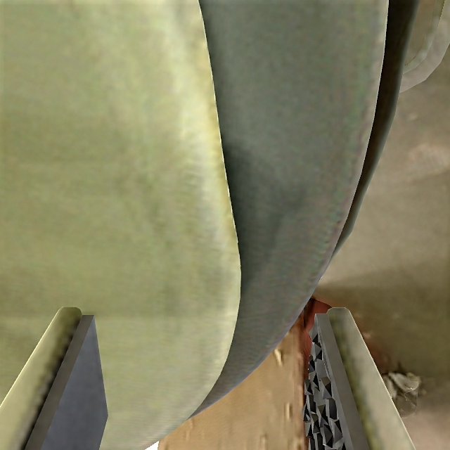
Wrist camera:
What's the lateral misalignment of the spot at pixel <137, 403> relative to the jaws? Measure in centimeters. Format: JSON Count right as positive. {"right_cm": -2.5}
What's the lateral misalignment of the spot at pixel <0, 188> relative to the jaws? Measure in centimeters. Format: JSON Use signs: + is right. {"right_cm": -4.1}
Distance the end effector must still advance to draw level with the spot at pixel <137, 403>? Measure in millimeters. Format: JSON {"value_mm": 50}
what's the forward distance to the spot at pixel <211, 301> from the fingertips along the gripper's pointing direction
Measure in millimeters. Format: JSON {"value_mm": 32}
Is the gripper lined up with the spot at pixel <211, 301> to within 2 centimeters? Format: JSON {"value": true}
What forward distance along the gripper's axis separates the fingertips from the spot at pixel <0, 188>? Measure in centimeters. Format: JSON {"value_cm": 1.9}
